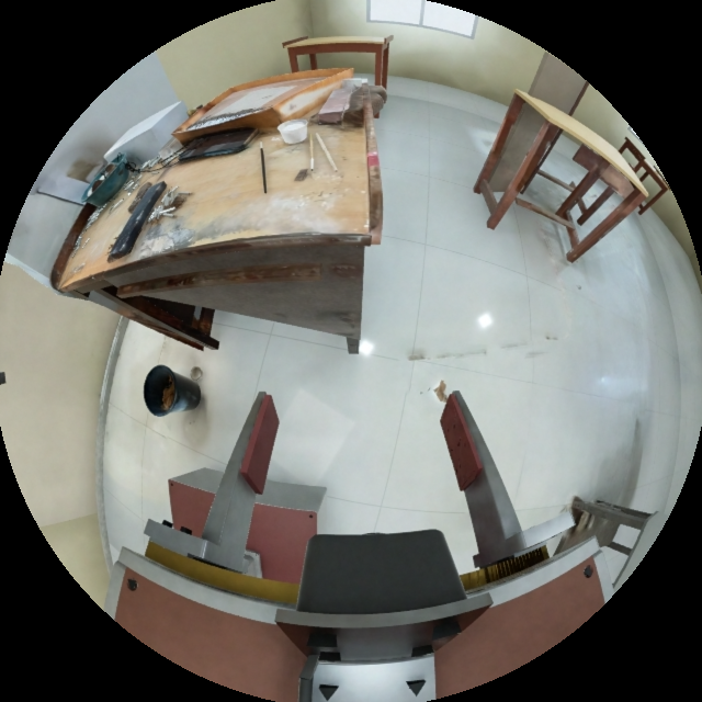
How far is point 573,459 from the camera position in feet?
2.919

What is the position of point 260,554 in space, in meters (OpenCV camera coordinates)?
(-0.304, 0.683, 0.593)

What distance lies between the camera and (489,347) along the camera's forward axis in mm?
1048

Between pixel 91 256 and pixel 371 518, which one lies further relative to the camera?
pixel 371 518

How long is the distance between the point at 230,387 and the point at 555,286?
6.226 ft

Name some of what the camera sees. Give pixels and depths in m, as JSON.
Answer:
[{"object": "shallow orange-brown tray", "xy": [313, 92], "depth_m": 0.304}, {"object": "flat black slab", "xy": [231, 143], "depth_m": 0.306}, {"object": "pink block", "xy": [339, 102], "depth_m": 0.308}, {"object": "dark grey slab", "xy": [121, 241], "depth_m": 0.250}, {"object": "dark blue waste bin", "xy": [163, 385], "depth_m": 0.932}]

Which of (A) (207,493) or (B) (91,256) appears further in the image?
(A) (207,493)

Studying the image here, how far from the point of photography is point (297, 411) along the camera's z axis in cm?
100.5

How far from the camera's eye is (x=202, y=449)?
0.968 m

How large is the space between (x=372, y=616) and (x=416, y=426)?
3.411 feet

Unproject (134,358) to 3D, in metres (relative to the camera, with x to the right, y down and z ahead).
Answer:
(-1.297, 0.043, 1.080)

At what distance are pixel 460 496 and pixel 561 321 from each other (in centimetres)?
111.5

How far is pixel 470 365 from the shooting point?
3.382ft

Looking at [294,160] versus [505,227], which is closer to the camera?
[294,160]

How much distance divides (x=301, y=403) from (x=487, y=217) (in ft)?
4.985

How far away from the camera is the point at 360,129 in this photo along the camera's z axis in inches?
12.28

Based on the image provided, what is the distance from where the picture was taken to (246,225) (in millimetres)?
262

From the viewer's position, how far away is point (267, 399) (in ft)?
0.355
